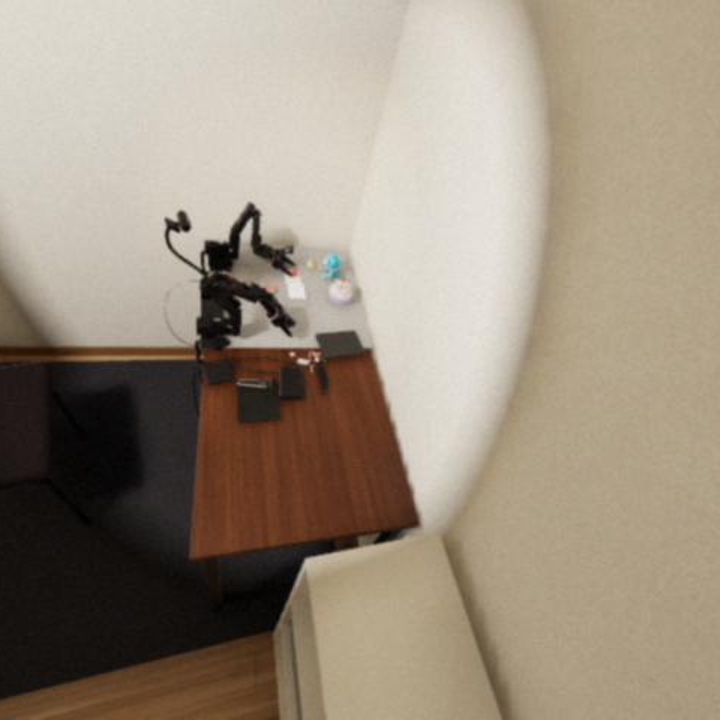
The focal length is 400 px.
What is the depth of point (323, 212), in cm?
164.0
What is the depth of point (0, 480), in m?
1.069
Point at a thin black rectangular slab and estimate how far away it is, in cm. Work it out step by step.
Position in the image: (249, 408)
Opposite edges: (237, 401), (278, 399)
Size in the image = √((278 - 237)² + (401 - 399)²) = 41 px
Physical size ≈ 11.5 cm
Depth = focal length · physical size / size in the image = 400 · 11.5 / 41 = 112.2 cm
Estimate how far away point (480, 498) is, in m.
0.800
